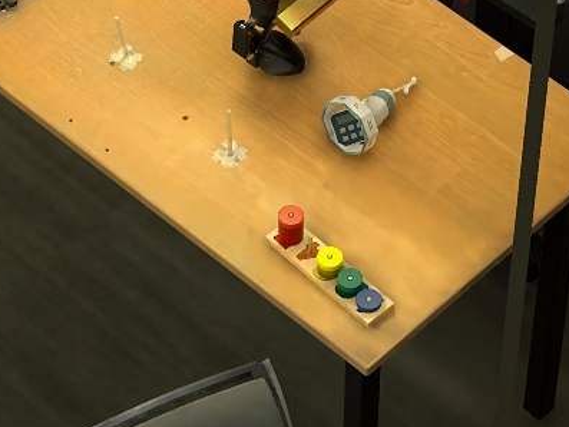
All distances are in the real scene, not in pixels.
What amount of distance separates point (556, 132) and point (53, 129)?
763 mm

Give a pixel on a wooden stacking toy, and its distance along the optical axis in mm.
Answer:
[307, 255], 4167 mm

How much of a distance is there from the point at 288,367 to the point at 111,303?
0.34 meters

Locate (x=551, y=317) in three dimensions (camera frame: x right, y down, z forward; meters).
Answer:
(0.433, 0.169, 4.639)

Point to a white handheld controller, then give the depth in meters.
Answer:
(353, 123), 4.299 meters

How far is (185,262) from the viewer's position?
510.6cm

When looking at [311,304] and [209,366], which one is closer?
[311,304]

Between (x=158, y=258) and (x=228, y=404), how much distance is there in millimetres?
1423

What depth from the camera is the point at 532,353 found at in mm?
4753

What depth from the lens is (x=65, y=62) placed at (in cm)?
441.7

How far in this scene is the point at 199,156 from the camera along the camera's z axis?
4299 millimetres

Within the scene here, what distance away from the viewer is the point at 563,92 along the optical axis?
4.38 meters

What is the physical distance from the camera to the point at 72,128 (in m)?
4.33

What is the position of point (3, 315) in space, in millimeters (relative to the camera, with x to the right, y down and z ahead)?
(-495, 181, 5033)

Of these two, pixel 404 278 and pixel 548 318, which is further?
pixel 548 318

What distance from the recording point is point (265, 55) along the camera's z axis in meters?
4.38

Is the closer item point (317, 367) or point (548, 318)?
point (548, 318)

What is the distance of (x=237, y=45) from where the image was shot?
4.33 m

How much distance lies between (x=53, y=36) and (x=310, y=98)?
418 mm
